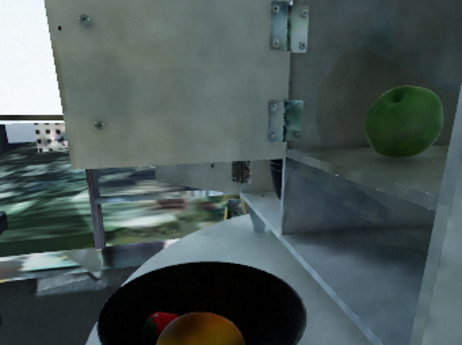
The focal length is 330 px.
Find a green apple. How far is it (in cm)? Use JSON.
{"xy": [390, 125], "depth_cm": 28.8}
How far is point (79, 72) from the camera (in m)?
0.321
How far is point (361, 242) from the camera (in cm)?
40.7
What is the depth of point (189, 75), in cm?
34.3
